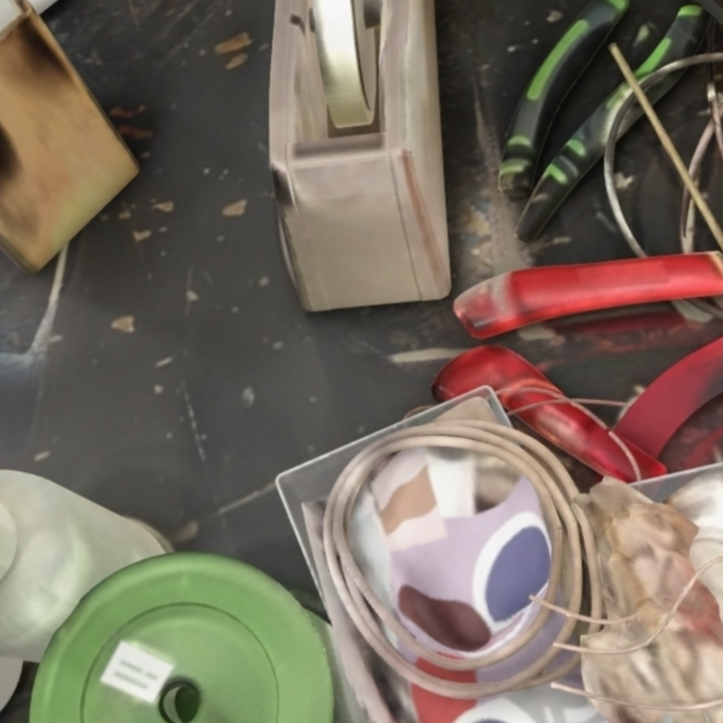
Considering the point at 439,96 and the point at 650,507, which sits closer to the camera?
the point at 650,507

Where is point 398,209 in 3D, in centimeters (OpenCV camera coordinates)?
(1.4, -5.7, 48.5)

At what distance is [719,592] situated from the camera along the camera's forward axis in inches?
16.78

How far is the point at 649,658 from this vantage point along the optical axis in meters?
0.423

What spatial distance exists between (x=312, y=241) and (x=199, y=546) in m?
0.133

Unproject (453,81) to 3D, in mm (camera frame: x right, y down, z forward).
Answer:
(41, -126, 586)

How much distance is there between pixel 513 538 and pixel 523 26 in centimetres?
24.7

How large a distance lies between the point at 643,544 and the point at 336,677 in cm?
13.8

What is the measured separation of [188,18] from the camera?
2.026 feet

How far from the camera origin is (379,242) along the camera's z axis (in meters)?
0.506

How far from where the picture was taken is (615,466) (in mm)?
503

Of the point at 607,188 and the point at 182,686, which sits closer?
the point at 182,686

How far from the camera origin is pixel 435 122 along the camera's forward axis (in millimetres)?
550

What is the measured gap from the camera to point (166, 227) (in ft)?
1.911

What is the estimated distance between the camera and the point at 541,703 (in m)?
0.449

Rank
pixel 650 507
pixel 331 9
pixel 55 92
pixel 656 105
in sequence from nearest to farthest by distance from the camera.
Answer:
1. pixel 650 507
2. pixel 331 9
3. pixel 55 92
4. pixel 656 105

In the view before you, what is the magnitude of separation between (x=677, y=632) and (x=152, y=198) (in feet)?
0.993
